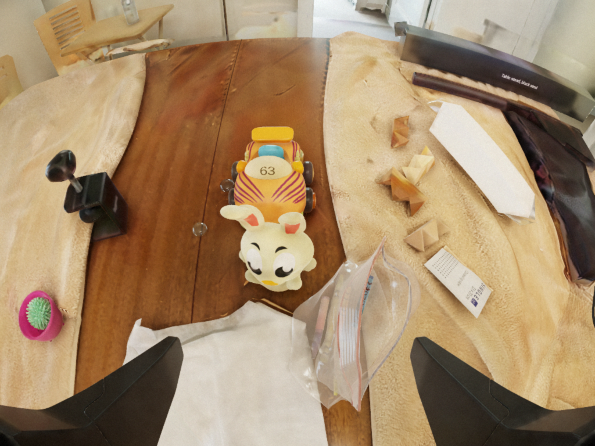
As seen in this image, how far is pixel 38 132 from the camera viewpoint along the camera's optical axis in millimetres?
441

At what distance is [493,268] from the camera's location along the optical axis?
0.300m

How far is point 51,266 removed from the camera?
0.928ft

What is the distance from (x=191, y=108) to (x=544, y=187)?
600 millimetres

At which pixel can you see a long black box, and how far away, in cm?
[457, 48], 48.8 cm

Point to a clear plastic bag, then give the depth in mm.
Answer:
[325,336], 261 mm

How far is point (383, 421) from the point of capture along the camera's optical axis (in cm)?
22.9

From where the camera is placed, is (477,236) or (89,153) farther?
(89,153)

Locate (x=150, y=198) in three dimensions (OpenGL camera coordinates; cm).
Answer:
(-19.4, 3.2, -36.3)

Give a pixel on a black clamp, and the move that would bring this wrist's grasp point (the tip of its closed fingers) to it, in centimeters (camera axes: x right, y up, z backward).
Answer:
(104, 202), offset (-21.2, 6.9, -18.1)

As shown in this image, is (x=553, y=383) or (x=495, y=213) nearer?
(x=553, y=383)

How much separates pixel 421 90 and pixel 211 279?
0.479 metres

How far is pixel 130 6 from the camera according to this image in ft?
2.579

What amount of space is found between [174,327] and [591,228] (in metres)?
0.556

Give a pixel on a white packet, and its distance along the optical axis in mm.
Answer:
(452, 277), 281 mm

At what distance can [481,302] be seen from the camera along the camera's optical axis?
0.267 metres

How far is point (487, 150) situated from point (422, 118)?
15.1cm

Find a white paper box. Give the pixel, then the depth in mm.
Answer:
[449, 129], 347 mm

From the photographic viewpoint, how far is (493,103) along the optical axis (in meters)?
0.474

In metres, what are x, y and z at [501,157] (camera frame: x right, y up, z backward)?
(0.267, 0.086, -0.324)

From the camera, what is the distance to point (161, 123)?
17.44 inches

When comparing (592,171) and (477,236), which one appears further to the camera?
(592,171)

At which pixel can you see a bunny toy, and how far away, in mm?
[263, 255], 224 mm
